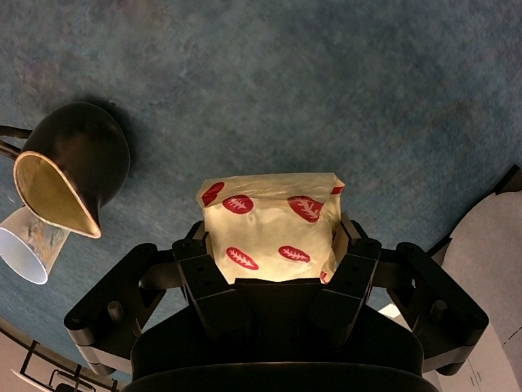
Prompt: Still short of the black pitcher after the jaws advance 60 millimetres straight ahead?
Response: No

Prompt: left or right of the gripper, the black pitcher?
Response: Left

